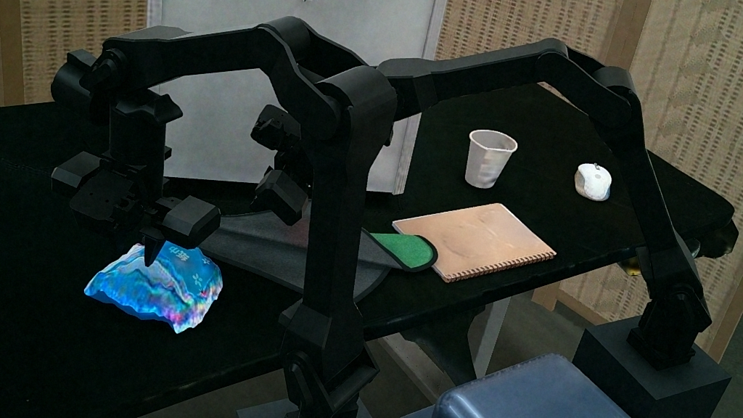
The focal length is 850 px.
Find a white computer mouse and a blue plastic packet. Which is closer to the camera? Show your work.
White computer mouse: at (589, 183), depth: about 146.1 cm
Blue plastic packet: at (185, 298), depth: about 102.0 cm
Comparison: 102.0 < 146.1
Answer: blue plastic packet
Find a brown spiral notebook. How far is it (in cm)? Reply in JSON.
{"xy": [493, 239], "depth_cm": 128.9}
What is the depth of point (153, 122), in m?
0.846
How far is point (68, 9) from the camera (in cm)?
184.9
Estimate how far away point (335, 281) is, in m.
0.785
